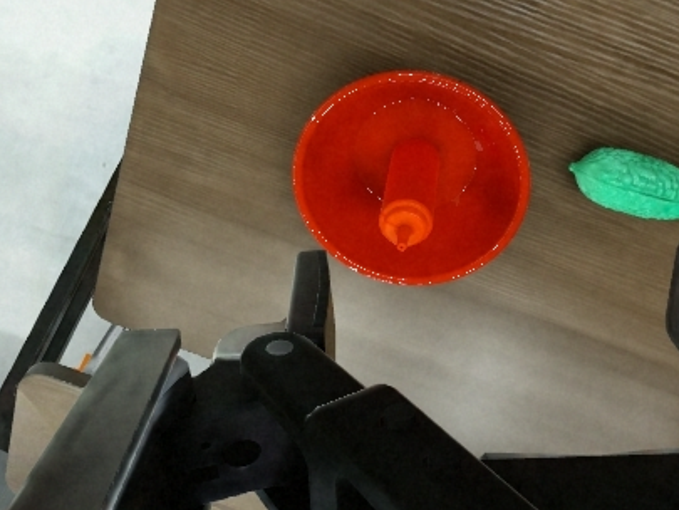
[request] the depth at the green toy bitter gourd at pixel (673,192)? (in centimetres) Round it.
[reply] 51cm.
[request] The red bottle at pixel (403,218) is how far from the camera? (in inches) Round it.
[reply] 19in.
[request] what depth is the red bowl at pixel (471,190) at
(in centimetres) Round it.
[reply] 57cm.
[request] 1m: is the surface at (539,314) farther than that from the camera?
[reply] No.
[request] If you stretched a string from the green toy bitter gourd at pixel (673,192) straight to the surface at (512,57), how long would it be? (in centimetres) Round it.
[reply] 14cm.
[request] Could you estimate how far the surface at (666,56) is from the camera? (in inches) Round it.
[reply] 20in.
